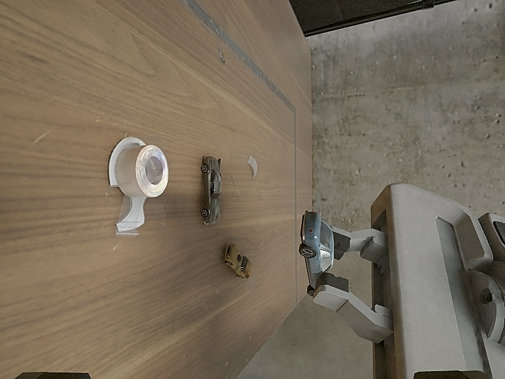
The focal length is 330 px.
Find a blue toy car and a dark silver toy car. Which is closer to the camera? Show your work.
Blue toy car: at (313, 246), depth ~ 20.6 cm
Dark silver toy car: at (209, 162), depth ~ 38.6 cm
Depths: 20.6 < 38.6
Answer: blue toy car
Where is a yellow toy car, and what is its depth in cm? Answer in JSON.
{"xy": [232, 258], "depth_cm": 43.9}
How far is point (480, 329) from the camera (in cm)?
20.9
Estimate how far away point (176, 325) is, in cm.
33.7
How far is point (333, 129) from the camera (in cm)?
103.0
